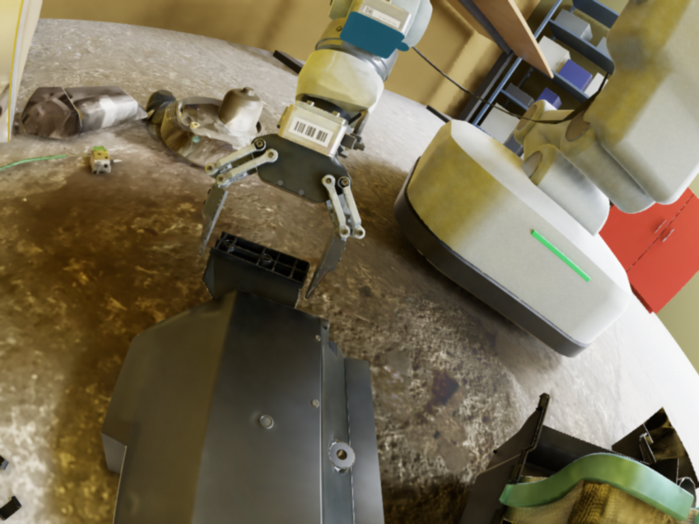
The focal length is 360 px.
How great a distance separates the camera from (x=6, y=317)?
0.774 ft

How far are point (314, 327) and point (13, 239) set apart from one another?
0.379m

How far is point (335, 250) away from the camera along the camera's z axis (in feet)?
0.998

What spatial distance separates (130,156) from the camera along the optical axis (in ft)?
1.664

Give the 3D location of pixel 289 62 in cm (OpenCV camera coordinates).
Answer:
(-28.7, -94.8, 149.6)

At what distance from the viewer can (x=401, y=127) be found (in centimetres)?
159.6

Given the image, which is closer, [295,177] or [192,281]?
[295,177]

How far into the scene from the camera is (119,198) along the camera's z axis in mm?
433

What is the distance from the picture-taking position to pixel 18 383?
0.683ft

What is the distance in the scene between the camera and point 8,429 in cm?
17.7

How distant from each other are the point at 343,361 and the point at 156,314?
20.9 cm

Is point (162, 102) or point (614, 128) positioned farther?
point (162, 102)

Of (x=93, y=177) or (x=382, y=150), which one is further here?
(x=382, y=150)

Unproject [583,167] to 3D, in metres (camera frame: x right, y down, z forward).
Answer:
(0.420, -0.169, 0.528)

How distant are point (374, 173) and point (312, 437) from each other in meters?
0.840

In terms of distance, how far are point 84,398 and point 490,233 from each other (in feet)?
2.002

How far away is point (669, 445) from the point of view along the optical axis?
512 millimetres
